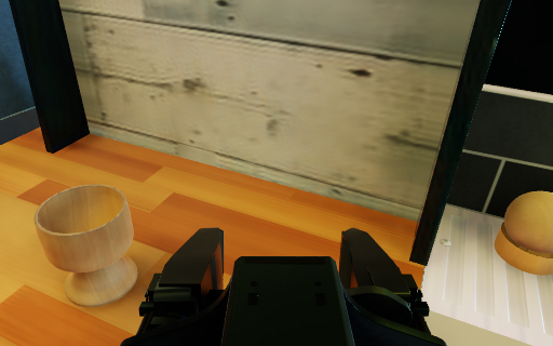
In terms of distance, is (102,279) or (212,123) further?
(212,123)

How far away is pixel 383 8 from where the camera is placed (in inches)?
9.64

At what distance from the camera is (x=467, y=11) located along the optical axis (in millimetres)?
228

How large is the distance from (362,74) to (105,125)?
262mm

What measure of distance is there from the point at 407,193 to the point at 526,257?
8.5cm

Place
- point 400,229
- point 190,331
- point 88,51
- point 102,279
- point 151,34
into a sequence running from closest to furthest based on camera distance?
point 190,331 → point 102,279 → point 400,229 → point 151,34 → point 88,51

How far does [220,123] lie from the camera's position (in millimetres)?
340

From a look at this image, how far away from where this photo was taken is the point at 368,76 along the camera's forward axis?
269mm

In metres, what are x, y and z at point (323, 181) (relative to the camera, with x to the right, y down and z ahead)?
(0.038, 0.007, 0.325)

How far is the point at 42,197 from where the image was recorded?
1.046 ft

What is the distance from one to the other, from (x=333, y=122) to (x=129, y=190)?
174 millimetres

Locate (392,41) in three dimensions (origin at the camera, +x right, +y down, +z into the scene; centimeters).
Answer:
(7.3, -8.2, 25.2)

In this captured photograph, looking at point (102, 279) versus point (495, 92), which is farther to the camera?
point (495, 92)

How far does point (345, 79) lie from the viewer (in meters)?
0.277

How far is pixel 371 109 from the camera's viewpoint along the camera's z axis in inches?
11.01

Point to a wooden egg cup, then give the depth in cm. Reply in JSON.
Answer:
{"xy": [91, 245], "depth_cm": 20.5}

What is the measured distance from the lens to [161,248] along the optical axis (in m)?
0.275

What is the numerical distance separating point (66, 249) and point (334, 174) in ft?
0.637
